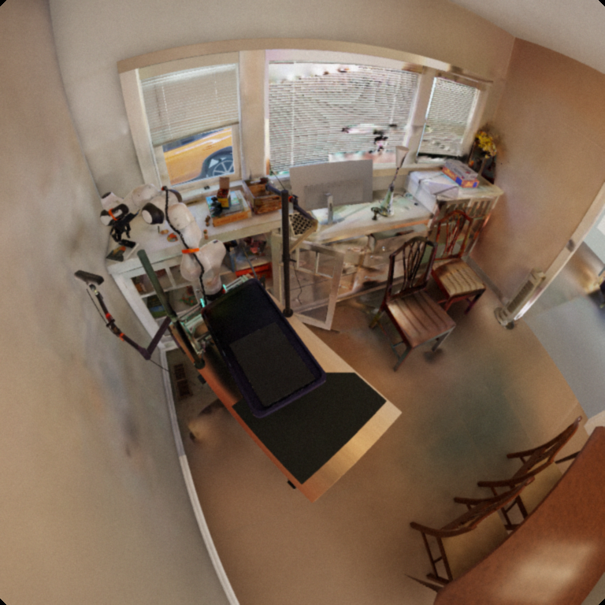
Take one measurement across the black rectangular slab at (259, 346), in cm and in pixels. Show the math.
Real size: about 33.2 cm
Edges: (227, 366), (292, 327)
Size in the image = sqrt((292 - 227)^2 + (366 - 327)^2) = 76 px
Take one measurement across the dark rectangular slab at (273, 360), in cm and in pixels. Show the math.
Real size: about 23.1 cm
Edges: (246, 376), (294, 349)
Size in the image = sqrt((294 - 246)^2 + (376 - 349)^2) = 55 px
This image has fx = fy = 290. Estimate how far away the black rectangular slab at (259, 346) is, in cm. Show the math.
Distance = focal length * real size / size in the image = 290 * 33.2 / 76 = 126.7 cm
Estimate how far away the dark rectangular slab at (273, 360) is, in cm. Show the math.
Distance = focal length * real size / size in the image = 290 * 23.1 / 55 = 121.8 cm
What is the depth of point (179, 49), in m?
1.072
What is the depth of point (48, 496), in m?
0.455
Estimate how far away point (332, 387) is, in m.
1.352
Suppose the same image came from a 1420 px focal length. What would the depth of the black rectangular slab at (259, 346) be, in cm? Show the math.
Distance = focal length * real size / size in the image = 1420 * 33.2 / 76 = 620.3 cm
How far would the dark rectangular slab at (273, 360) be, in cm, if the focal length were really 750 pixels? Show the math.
Distance = focal length * real size / size in the image = 750 * 23.1 / 55 = 315.0 cm
